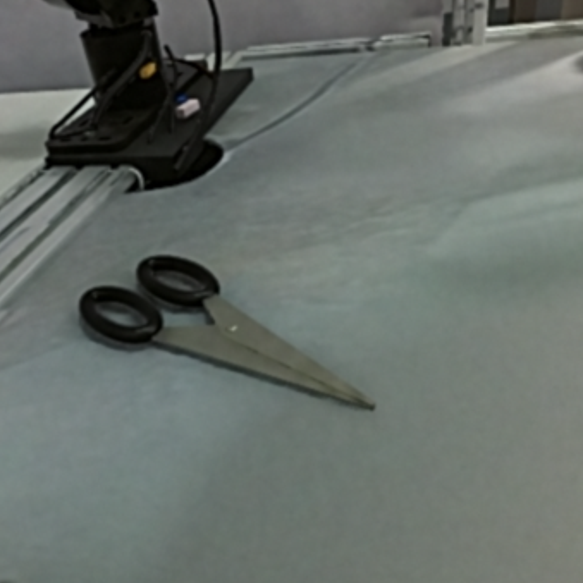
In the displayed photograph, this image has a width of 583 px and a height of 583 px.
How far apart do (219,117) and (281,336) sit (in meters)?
0.30

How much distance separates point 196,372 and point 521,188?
21.7cm

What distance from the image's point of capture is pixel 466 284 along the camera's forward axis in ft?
0.98

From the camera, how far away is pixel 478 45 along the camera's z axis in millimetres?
592

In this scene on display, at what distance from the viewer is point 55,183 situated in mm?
443

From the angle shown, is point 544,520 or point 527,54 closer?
point 544,520

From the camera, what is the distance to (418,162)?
0.41 metres

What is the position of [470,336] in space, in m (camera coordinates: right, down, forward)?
(0.073, 0.019, 0.268)

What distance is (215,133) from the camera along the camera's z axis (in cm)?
49.5

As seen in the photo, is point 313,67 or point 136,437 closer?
point 136,437

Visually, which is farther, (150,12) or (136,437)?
(150,12)

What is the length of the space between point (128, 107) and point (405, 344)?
1.153 feet

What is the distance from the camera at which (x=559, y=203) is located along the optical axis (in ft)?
1.14

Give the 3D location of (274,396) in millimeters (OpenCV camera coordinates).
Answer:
(-7, 42, 249)

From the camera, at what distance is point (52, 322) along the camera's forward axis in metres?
0.31

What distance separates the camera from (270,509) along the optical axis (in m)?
0.21

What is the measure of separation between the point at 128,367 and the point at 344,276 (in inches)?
4.51

